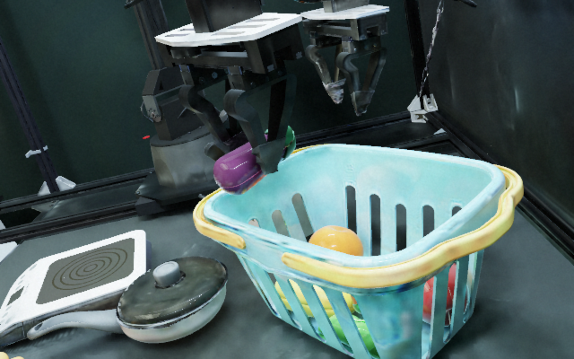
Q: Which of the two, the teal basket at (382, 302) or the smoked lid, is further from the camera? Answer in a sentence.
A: The smoked lid is more distant.
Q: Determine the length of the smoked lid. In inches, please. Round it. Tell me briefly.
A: 5 in, roughly.
